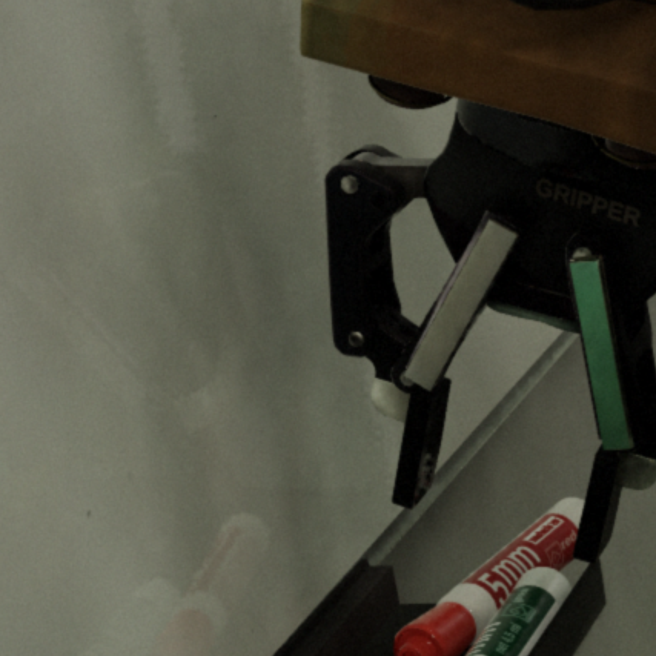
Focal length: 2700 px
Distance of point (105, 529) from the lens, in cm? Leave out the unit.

70.0

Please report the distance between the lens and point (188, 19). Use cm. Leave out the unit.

76.8

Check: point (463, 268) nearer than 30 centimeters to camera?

No.

